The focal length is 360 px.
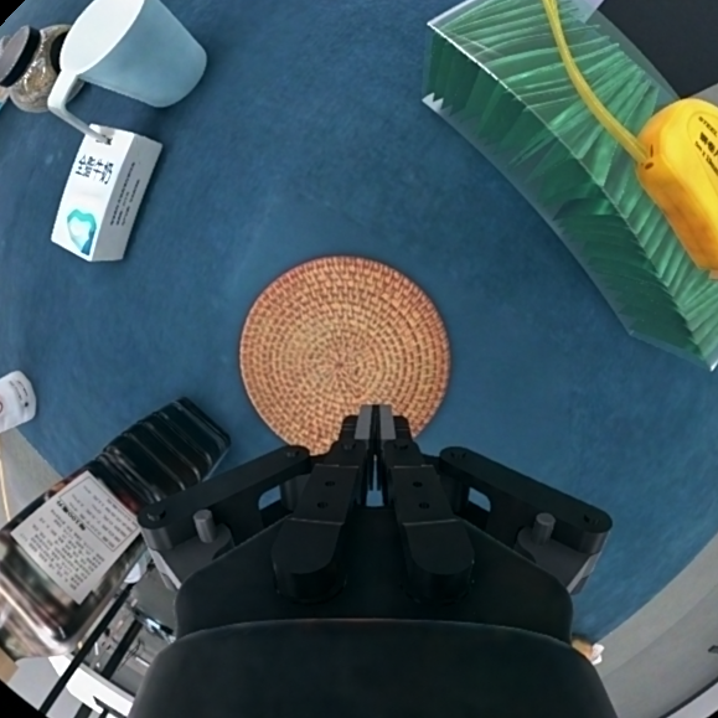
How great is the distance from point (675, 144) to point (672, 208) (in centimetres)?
3.5

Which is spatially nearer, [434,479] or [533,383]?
[434,479]

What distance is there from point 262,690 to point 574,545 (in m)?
0.081

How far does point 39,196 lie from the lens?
0.262 meters

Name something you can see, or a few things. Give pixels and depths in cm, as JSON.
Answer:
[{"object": "dark bottle", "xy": [42, 599], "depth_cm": 9.3}, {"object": "white milk carton", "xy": [91, 221], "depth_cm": 21.8}, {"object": "light blue cup", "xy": [156, 40], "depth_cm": 15.1}, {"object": "yellow tape measure", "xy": [695, 153], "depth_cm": 8.6}, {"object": "white drink bottle", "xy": [1, 399], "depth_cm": 27.3}]

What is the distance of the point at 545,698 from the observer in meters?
0.019

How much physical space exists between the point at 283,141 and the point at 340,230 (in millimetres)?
83

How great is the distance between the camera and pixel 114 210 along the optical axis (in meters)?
0.226

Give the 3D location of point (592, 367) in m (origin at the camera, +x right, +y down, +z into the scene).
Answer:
(0.180, 0.005, 0.241)

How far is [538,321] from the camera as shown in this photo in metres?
0.239

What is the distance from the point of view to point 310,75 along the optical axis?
21.4 centimetres

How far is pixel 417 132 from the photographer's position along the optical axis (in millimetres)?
217

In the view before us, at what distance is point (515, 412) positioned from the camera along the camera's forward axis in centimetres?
25.7

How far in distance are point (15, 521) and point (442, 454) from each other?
20.6cm

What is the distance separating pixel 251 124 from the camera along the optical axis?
0.228m

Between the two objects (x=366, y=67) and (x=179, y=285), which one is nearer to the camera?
(x=366, y=67)

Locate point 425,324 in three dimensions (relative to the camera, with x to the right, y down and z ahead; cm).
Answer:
(4.6, -2.4, 24.6)

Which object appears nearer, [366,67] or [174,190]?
[366,67]
